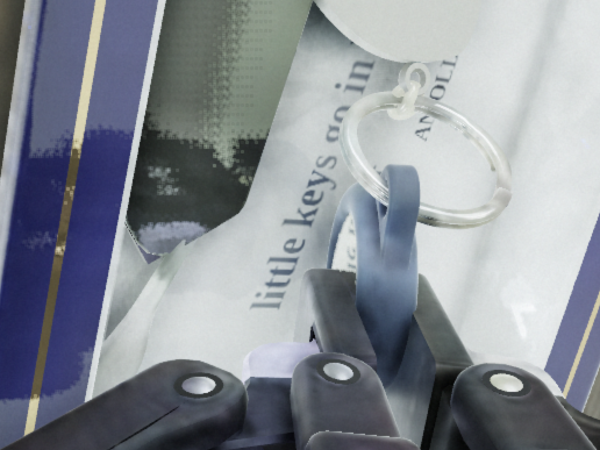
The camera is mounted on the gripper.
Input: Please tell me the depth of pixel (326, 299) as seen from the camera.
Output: about 14.7 cm
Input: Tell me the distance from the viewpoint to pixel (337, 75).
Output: about 16.7 cm
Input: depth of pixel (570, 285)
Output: about 19.5 cm
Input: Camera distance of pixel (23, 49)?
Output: about 11.0 cm
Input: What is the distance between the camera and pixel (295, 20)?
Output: about 15.0 cm
